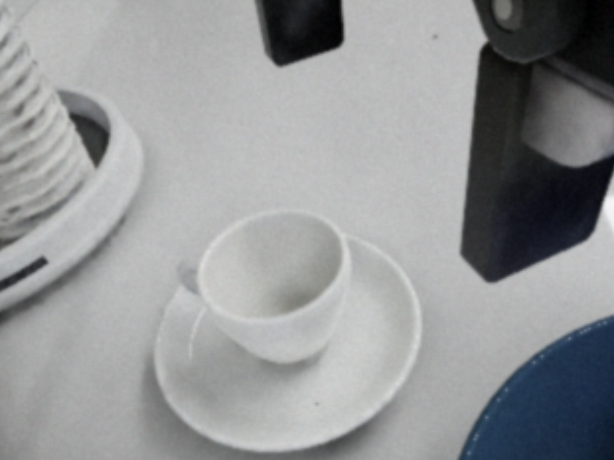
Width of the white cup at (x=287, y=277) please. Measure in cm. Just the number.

6.2

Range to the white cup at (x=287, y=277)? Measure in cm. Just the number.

25.9

